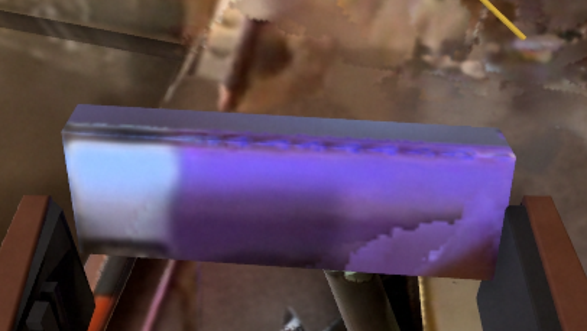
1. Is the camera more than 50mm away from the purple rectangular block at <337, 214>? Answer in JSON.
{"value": true}
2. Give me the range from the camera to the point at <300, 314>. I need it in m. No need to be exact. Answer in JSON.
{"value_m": 0.24}
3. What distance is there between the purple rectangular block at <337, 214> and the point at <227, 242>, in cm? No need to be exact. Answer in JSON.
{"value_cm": 2}
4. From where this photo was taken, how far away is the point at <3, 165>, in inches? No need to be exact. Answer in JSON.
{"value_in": 8}
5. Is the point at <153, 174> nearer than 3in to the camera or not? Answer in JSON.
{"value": false}
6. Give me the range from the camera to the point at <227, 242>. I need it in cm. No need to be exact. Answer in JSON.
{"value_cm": 12}
